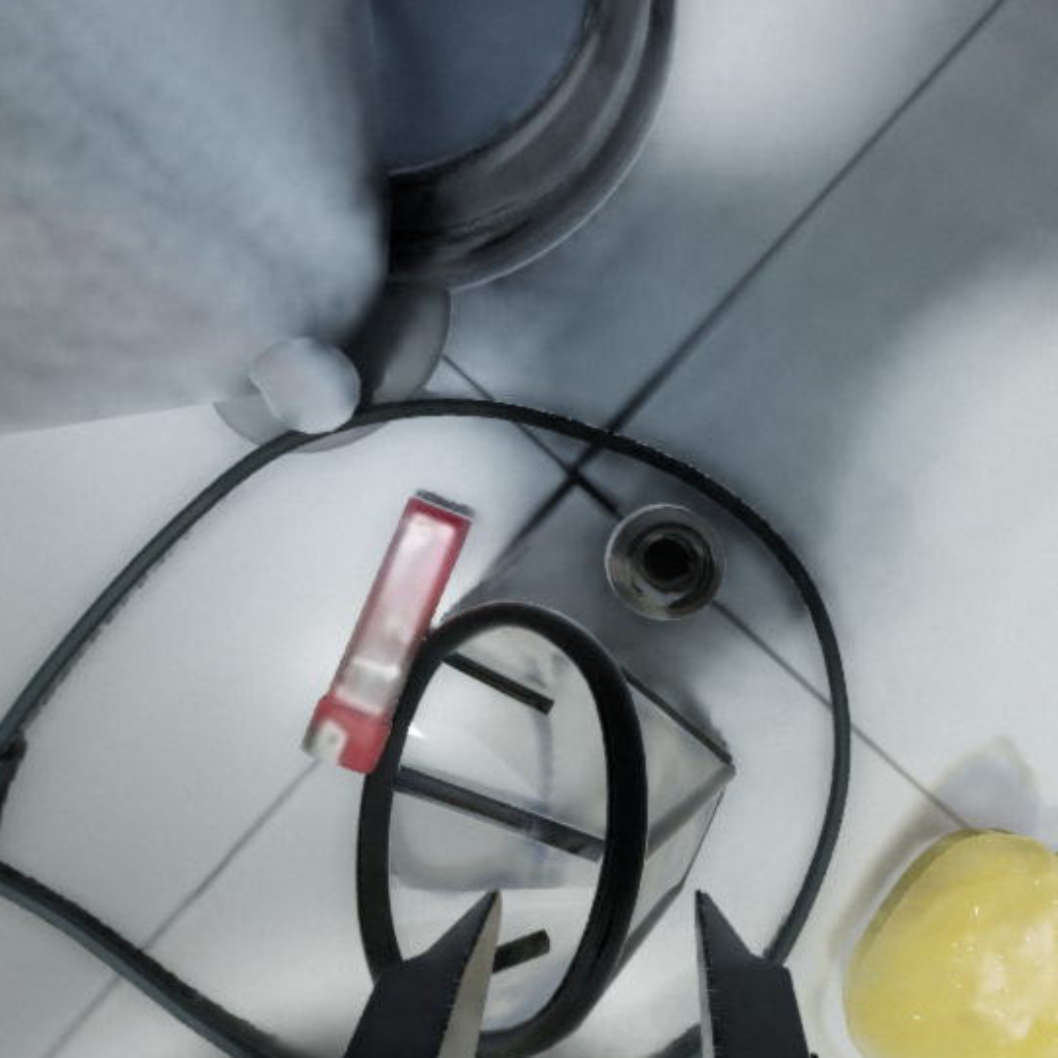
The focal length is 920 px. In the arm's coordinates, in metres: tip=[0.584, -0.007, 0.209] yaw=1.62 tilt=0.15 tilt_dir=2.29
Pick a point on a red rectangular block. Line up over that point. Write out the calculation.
Red rectangular block: at (405, 568)
Where the gripper would land: (574, 723)
Gap right in the picture ≈ -0.051 m
Gap up in the picture ≈ 0.053 m
Picture right, in the arm's axes = (cos(yaw), sin(yaw)) = (cos(1.62), sin(1.62)) = (-0.049, 0.999)
Picture up, in the arm's axes = (-sin(yaw), cos(yaw)) = (-0.999, -0.049)
Move = gap right * picture right + gap up * picture up = -0.051 * (-0.049, 0.999) + 0.053 * (-0.999, -0.049) = (-0.050, -0.054) m
Goal = tip + move = (0.584, -0.007) + (-0.050, -0.054) = (0.534, -0.061) m
Distance to move = sqrt((-0.050)^2 + (-0.054)^2) = 0.074 m
Lined up before the move (within 0.02 m)? 0.074 >= 0.02, so no
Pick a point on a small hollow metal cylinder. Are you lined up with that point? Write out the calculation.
Small hollow metal cylinder: at (684, 560)
Where the gripper would land: (574, 723)
Gap right in the picture ≈ 0.036 m
Gap up in the picture ≈ 0.053 m
Picture right, in the arm's axes = (cos(yaw), sin(yaw)) = (cos(1.62), sin(1.62)) = (-0.049, 0.999)
Picture up, in the arm's axes = (-sin(yaw), cos(yaw)) = (-0.999, -0.049)
Move = gap right * picture right + gap up * picture up = 0.036 * (-0.049, 0.999) + 0.053 * (-0.999, -0.049) = (-0.055, 0.033) m
Goal = tip + move = (0.584, -0.007) + (-0.055, 0.033) = (0.529, 0.026) m
Distance to move = sqrt((-0.055)^2 + 0.033^2) = 0.064 m
Lined up (within 0.02 m)? 0.064 >= 0.02, so no
